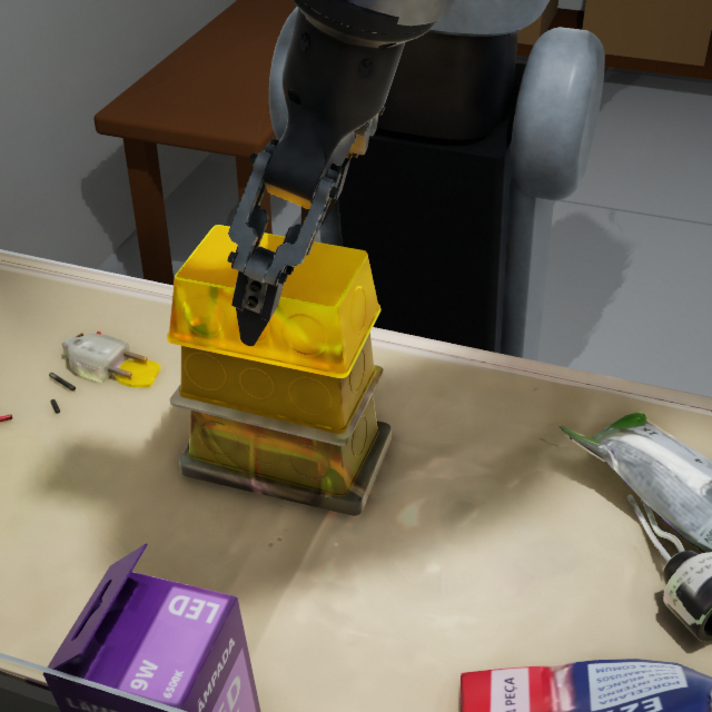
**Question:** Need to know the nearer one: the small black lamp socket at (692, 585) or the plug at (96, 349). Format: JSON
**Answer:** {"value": "small black lamp socket"}

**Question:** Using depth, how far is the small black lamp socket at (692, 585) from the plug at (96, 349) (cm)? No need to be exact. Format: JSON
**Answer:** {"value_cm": 41}

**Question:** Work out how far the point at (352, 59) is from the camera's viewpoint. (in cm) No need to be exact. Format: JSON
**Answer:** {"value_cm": 45}

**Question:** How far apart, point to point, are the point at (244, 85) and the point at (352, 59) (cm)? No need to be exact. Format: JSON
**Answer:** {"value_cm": 168}

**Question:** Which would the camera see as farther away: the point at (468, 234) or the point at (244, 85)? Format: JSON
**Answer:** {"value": "point at (244, 85)"}

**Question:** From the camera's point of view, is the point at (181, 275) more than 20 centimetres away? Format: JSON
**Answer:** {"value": true}

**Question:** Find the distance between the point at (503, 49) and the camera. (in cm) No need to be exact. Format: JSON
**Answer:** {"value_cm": 86}

